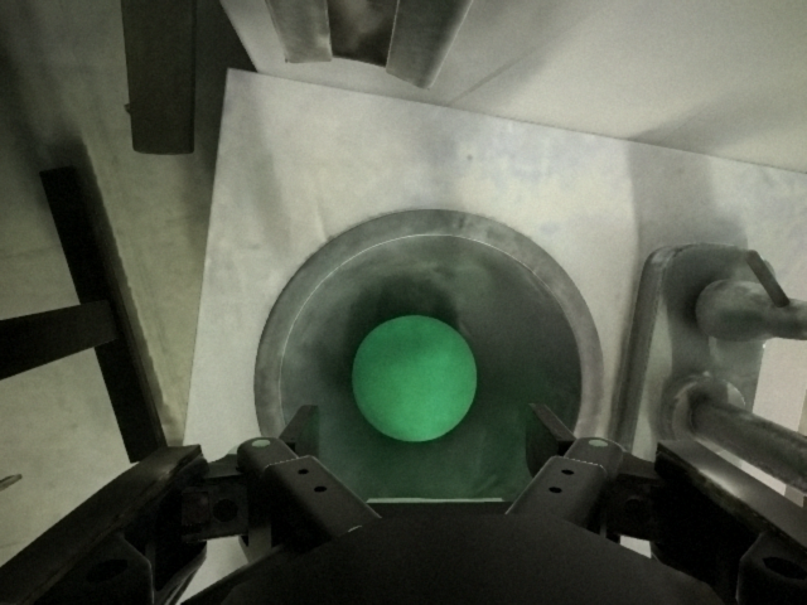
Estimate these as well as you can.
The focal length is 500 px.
**Question:** Which way and how far, horizontally and vertically, to line the fingers up with the point at (252, 106)? Reply in plain English.
**Answer:** For a straight-on approach to the point at (252, 106), shift the end effector 7.2 cm to the left and 12.6 cm up.

**Question:** Which way and how far, horizontally and vertically, to line the fingers up with the point at (424, 349)? Reply in plain English.
**Answer:** For a straight-on approach to the point at (424, 349), shift the end effector 0.3 cm to the right and 1.7 cm up.

**Question:** Which way and how far, horizontally and vertically, to line the fingers up with the tap knob @ (773, 316)? Reply in plain English.
**Answer:** For a straight-on approach to the tap knob @ (773, 316), shift the end effector 13.3 cm to the right and 3.9 cm up.

**Question:** Which way and how far, horizontally and vertically, to line the fingers up with the point at (512, 172)? Reply in plain English.
**Answer:** For a straight-on approach to the point at (512, 172), shift the end effector 4.4 cm to the right and 10.0 cm up.

**Question:** In the direction the gripper is pointing, how far off is the green toy ball @ (410, 390)? Reply in plain English.
**Answer:** The approach-axis offset between the TCP and the green toy ball @ (410, 390) is 5.1 cm.

